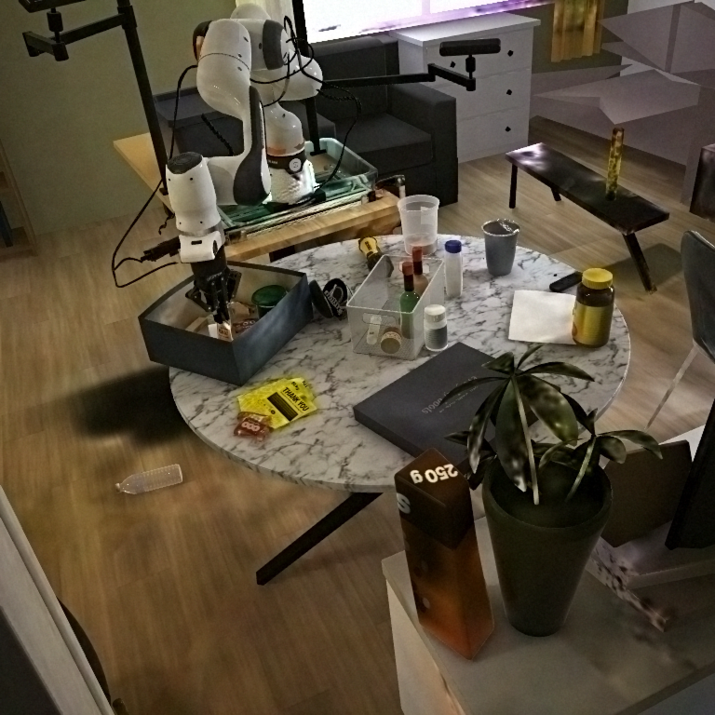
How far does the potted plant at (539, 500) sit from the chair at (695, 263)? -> Approximately 111cm.
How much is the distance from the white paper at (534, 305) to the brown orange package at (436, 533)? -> Approximately 83cm.
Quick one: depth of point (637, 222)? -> Approximately 280cm.
